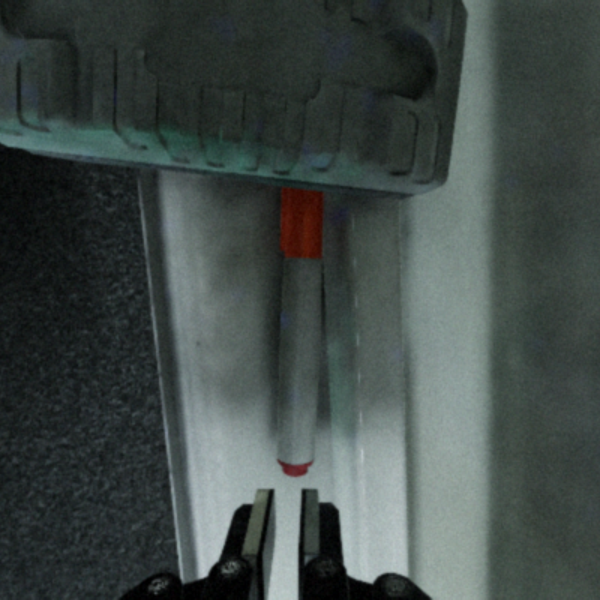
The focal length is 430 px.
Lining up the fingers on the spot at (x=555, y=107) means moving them two hundred thirty-nine millimetres to the right and two hundred thirty millimetres up.
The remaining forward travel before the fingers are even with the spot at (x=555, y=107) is two hundred seventy-nine millimetres.
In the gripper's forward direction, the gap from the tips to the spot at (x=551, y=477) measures two hundred seventy-eight millimetres.
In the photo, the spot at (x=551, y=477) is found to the right of the gripper.
